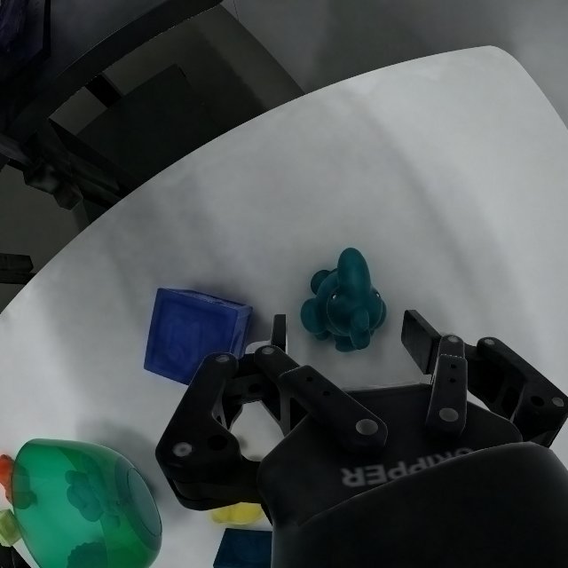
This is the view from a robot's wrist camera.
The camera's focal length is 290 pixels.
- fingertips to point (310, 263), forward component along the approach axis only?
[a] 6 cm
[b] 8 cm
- [a] 6 cm
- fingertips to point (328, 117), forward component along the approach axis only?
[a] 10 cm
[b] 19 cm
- [a] 10 cm
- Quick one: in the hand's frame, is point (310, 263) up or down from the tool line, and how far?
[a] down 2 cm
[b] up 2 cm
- [b] up 2 cm
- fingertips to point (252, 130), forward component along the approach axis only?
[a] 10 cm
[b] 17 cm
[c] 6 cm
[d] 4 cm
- [a] 10 cm
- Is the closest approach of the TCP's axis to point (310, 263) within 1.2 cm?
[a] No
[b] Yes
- [a] No
